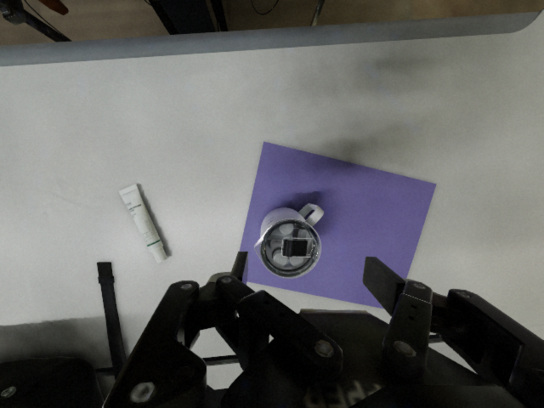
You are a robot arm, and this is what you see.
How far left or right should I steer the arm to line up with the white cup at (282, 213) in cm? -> 0.3 cm to the left
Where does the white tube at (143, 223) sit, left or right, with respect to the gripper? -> Left
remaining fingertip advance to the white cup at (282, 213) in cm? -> About 16.2 cm
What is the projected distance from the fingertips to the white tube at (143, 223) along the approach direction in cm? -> About 20.1 cm
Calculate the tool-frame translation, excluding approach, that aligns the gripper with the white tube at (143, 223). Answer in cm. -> 24.0 cm to the left, 2.4 cm down
